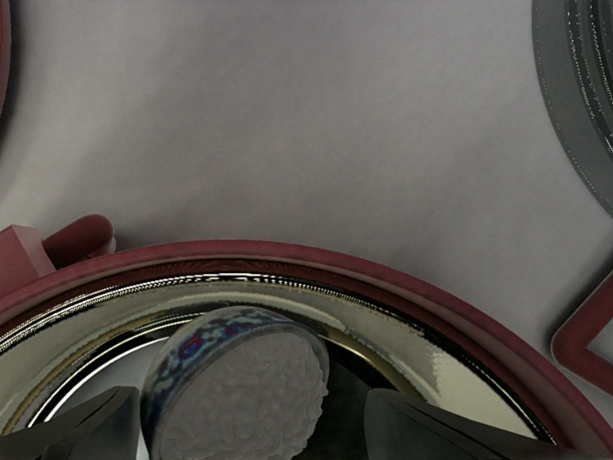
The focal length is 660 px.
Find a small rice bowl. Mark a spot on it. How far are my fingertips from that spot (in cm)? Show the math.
Where the fingertips would meet: at (251, 378), depth ≈ 13.9 cm
Small rice bowl: at (257, 380), depth ≈ 12.3 cm
Ahead = object depth - fingertip depth = 12.3 - 13.9 = -1.6 cm
Right of the fingertips ≈ 0.0 cm
Down from the fingertips ≈ -0.3 cm
Total distance = √(ahead² + right² + down²) = √((-1.6)² + 0.0² + (-0.3)²) = 1.6 cm
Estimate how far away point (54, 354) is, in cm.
15.2
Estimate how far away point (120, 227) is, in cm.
16.6
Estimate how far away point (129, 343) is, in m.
0.159
